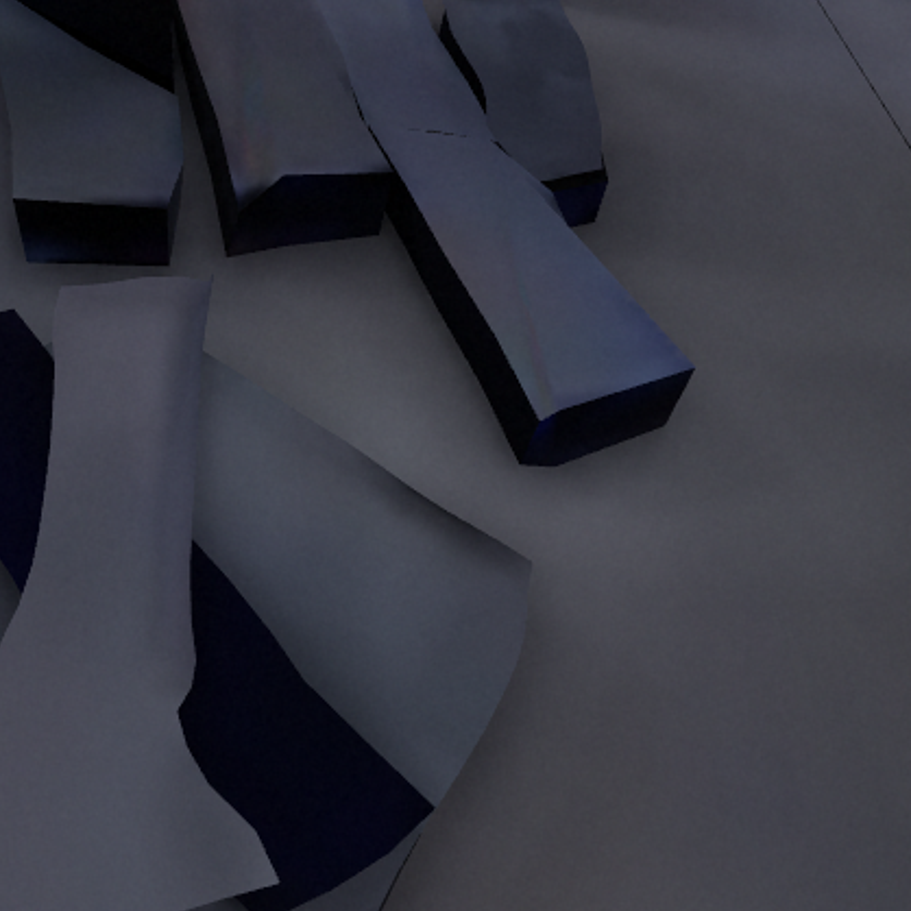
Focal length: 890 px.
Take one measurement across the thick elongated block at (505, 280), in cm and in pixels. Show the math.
Actual size ≈ 5.7 cm
Edge pixels: (441, 315), (581, 240)
Size in the image = sqrt((581 - 441)^2 + (315 - 240)^2) = 159 px
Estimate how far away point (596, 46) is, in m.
0.47
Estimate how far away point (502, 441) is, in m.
0.29
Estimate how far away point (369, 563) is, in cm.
22.1
